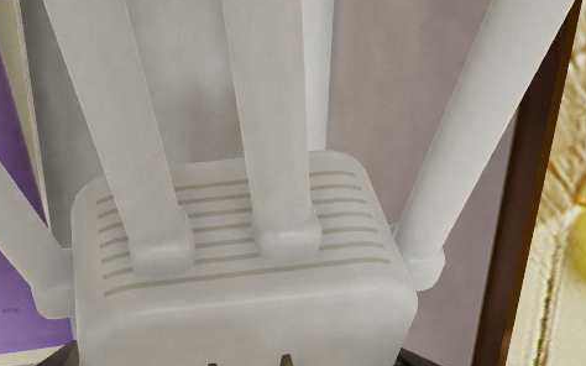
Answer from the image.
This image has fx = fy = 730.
Prompt: the depth at the white wifi repeater at pixel 225,291?
Response: 11.1 centimeters

Prompt: the depth at the spot at pixel 388,328?
Response: 12.4 centimeters

Prompt: the depth at the spot at pixel 459,38?
Response: 16.8 centimeters

Prompt: the depth at the spot at pixel 163,52?
Response: 22.9 centimeters

Prompt: the depth at the spot at pixel 53,315?
Response: 12.6 centimeters

Prompt: the depth at the spot at pixel 55,362?
Response: 12.8 centimeters

Prompt: Estimate the camera's range to the spot at pixel 241,170.
Response: 12.9 centimeters

